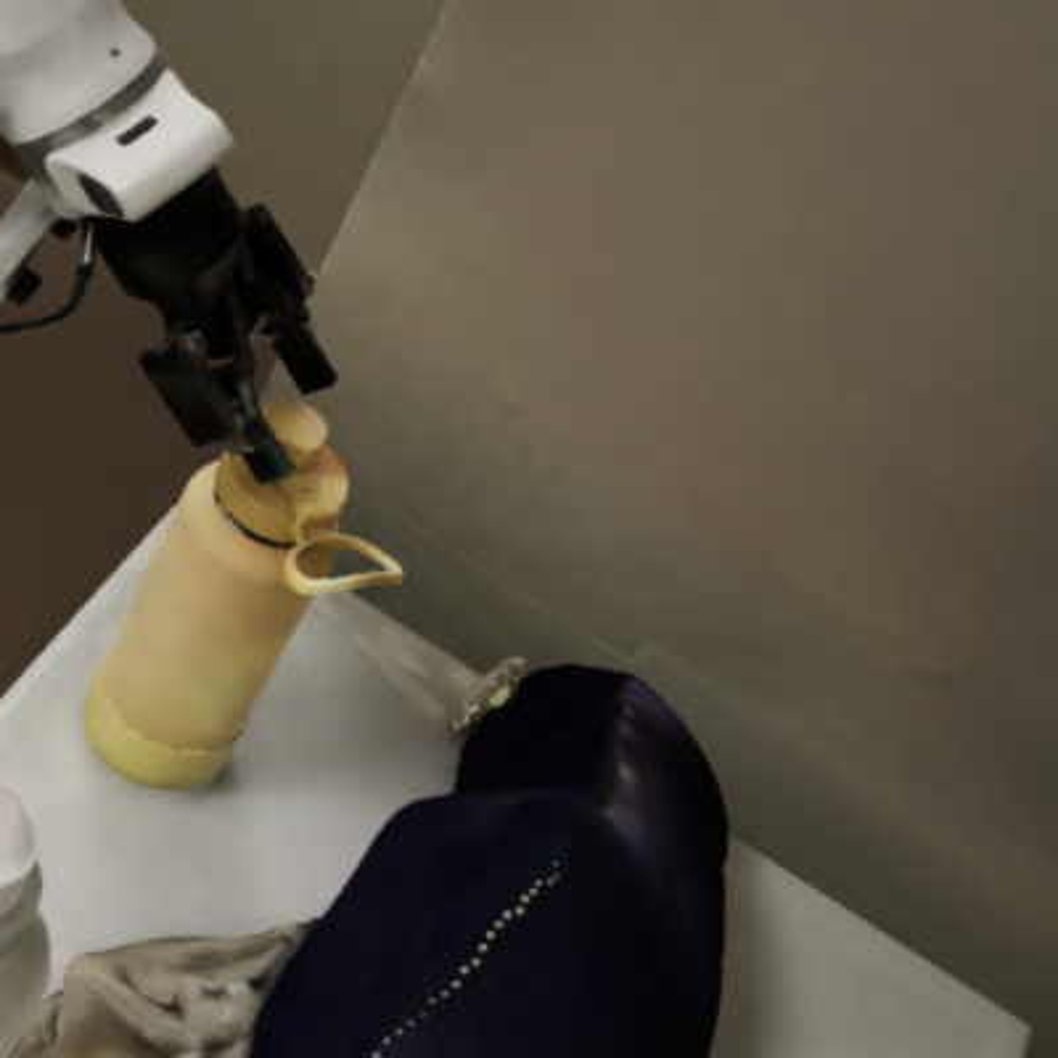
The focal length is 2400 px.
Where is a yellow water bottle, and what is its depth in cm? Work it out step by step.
Position in the image: (181, 622)
Endpoints: (132, 599), (274, 670)
Apparent size = √((274 - 132)² + (670 - 599)²) = 159 px
Physical size ≈ 9.0 cm
Depth = focal length × physical size / apparent size = 2400 × 9.0 / 159 = 135.8 cm
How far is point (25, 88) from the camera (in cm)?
114.3
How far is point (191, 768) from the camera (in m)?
1.403
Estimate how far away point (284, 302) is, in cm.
126.8
